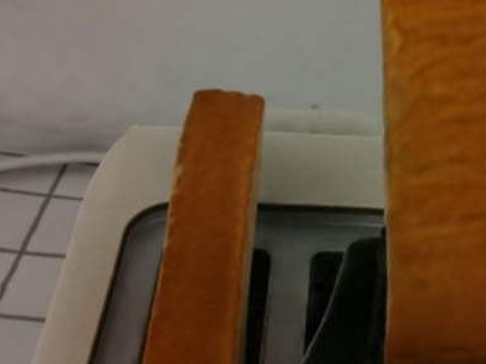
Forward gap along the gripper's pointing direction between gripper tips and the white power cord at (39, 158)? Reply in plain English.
Projected onto the approach axis, the distance from the fingertips to the white power cord at (39, 158) comes to 326 mm.
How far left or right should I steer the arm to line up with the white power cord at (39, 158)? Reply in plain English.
Measured left/right from the fingertips, the white power cord at (39, 158) sits 186 mm to the left.
